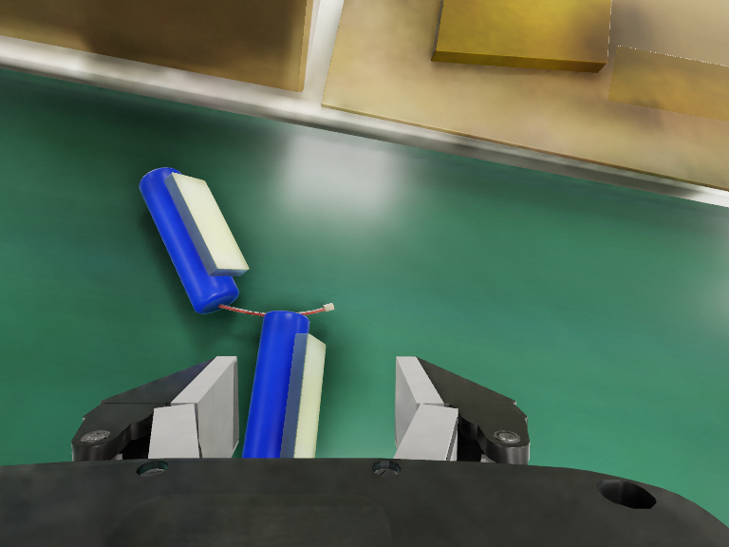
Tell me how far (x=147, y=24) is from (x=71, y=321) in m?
0.140

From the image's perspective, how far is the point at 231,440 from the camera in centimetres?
12.3

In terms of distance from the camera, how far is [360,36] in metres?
0.245

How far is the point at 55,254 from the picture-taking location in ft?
0.604

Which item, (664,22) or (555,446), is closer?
(555,446)

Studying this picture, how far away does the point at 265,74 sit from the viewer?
21.8 cm

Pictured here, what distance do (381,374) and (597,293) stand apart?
0.401 ft

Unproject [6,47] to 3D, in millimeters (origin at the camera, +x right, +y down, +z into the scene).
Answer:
(-176, -111, 204)

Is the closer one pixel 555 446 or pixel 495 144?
pixel 555 446

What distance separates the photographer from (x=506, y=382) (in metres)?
0.204

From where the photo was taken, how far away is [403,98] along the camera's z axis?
0.235m

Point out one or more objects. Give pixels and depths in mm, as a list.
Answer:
- cardboard mat [582, 119]: 254 mm

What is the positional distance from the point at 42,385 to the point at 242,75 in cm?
16.8

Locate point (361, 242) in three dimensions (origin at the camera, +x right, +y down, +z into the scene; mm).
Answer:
(-2, -15, 215)

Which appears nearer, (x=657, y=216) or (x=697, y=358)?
(x=697, y=358)

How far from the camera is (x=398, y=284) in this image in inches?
8.29

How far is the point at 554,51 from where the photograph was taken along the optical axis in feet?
0.847

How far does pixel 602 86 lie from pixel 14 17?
313mm
